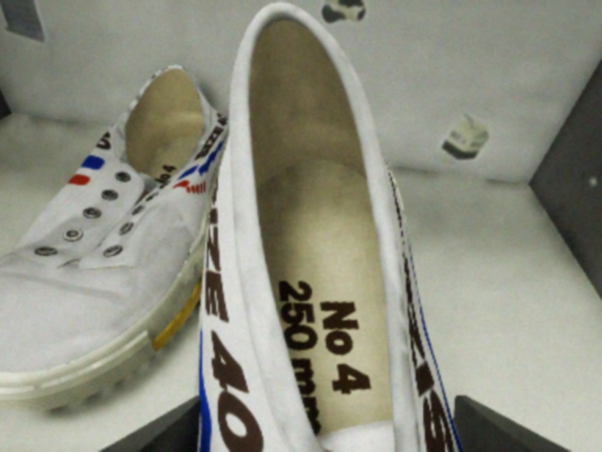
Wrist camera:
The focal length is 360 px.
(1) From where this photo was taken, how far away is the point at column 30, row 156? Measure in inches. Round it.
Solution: 13 in
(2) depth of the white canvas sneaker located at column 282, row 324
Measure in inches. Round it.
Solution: 5 in
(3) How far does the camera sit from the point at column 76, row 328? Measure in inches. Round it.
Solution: 6 in
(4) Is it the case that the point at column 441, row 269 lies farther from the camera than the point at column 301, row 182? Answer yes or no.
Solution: yes
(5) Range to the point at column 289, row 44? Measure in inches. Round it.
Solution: 3 in
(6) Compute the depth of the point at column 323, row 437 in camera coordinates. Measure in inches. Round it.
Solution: 3 in
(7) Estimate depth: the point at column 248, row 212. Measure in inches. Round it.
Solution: 3 in
